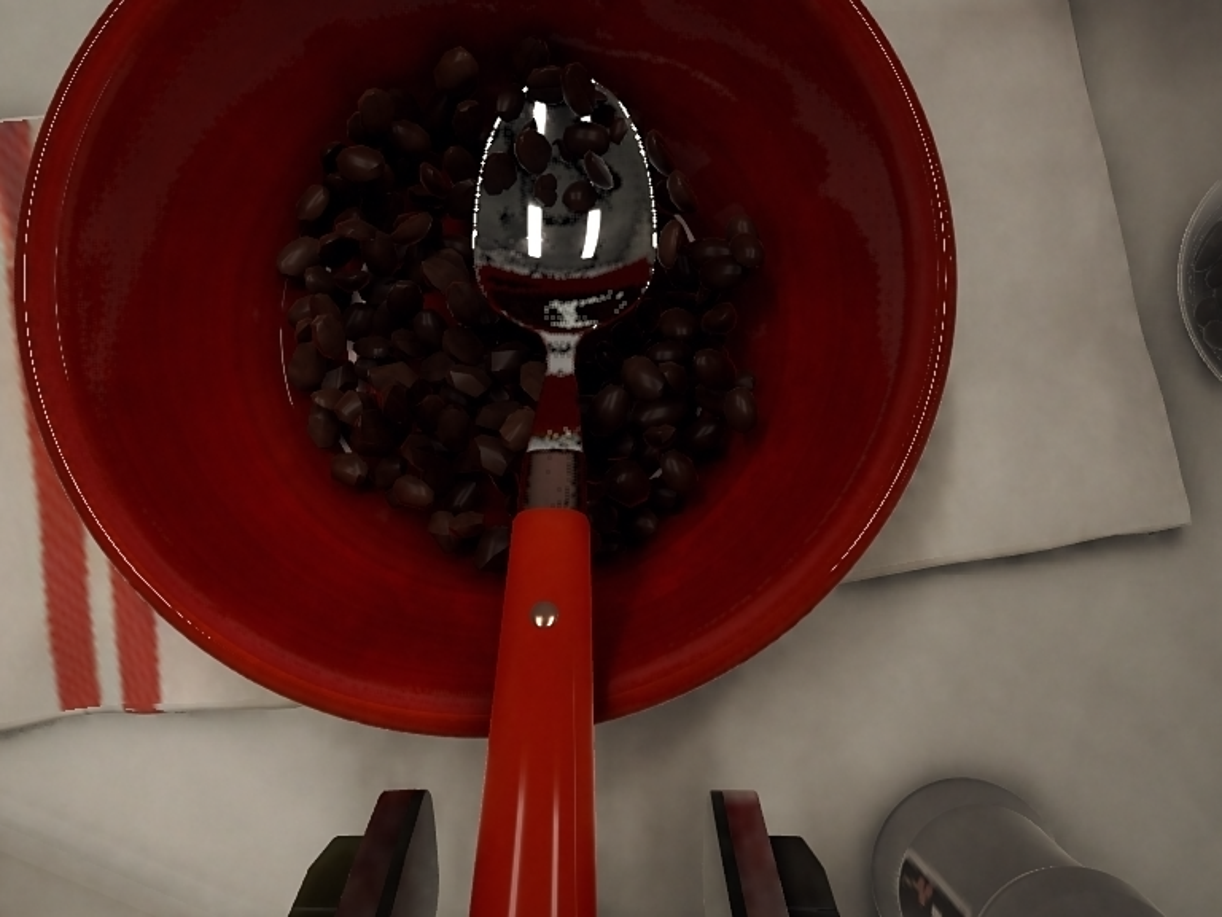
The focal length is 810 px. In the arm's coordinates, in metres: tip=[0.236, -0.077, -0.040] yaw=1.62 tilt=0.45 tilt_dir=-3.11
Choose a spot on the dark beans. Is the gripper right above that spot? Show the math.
Dark beans: at (608, 416)
Where the gripper would land: (573, 823)
Error right in the image ≈ 0.005 m
Error up in the image ≈ 0.070 m
Image right, in the arm's axes = (cos(yaw), sin(yaw)) = (cos(1.62), sin(1.62)) = (-0.049, 0.999)
Image up, in the arm's axes = (-sin(yaw), cos(yaw)) = (-0.999, -0.049)
Move = error right · image right + error up · image up = 0.005 · (-0.049, 0.999) + 0.070 · (-0.999, -0.049) = (-0.070, 0.002) m
Goal = tip + move = (0.236, -0.077) + (-0.070, 0.002) = (0.166, -0.075) m
Length of the move = √((-0.070)² + 0.002²) = 0.070 m
Lined up (within 0.02 m)? 0.070 ≥ 0.02, so no
